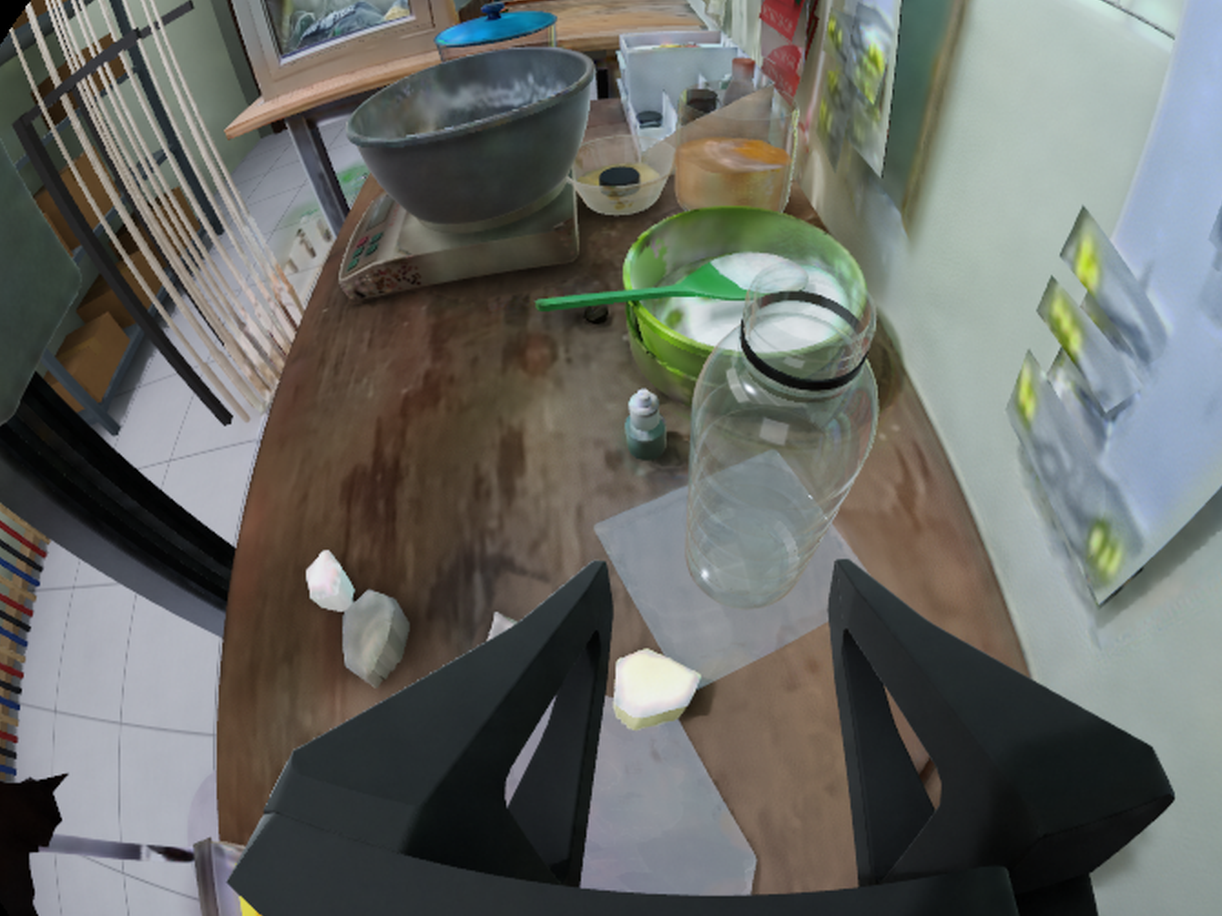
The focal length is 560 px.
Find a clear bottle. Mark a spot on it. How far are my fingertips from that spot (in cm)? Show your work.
Where the fingertips would meet: at (720, 584), depth ~ 11.4 cm
Clear bottle: at (753, 416), depth ~ 16.1 cm
Ahead = object depth - fingertip depth = 16.1 - 11.4 = 4.7 cm
Right of the fingertips ~ 1.2 cm
Down from the fingertips ~ -4.0 cm
Total distance = sqrt(ahead**2 + right**2 + down**2) = sqrt(4.7**2 + 1.2**2 + (-4.0)**2) = 6.3 cm
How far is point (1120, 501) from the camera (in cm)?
17.8
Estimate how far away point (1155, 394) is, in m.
0.15
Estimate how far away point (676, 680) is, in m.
0.26
